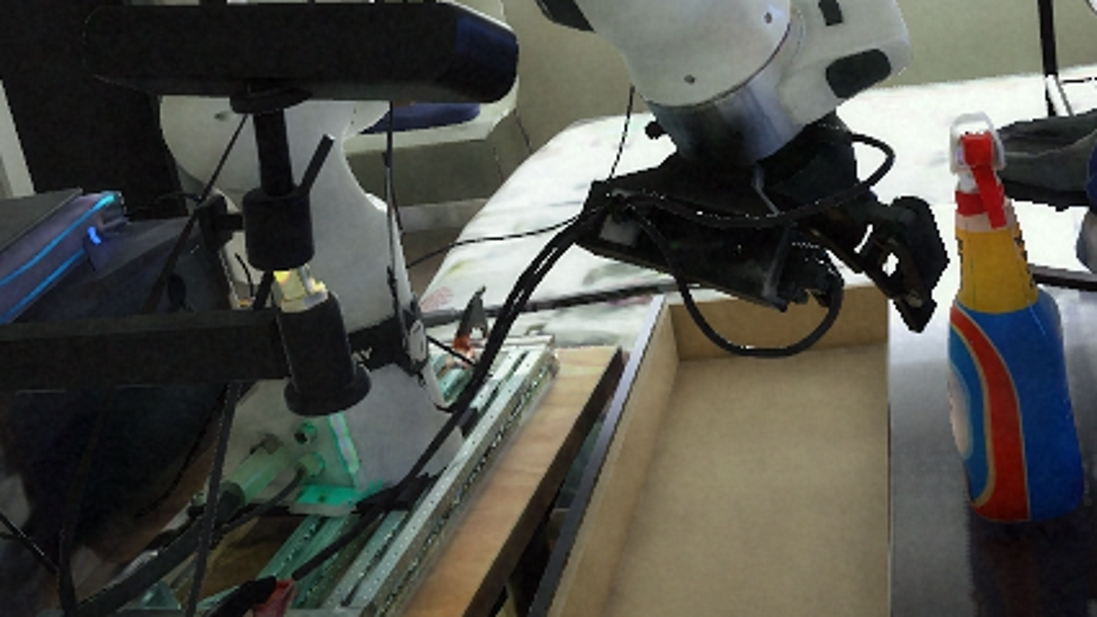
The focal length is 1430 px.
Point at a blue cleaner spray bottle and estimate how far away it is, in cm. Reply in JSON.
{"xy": [995, 326], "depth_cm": 90.3}
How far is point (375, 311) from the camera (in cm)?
116.5
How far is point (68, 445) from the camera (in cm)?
119.4
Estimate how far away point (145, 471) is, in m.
1.299
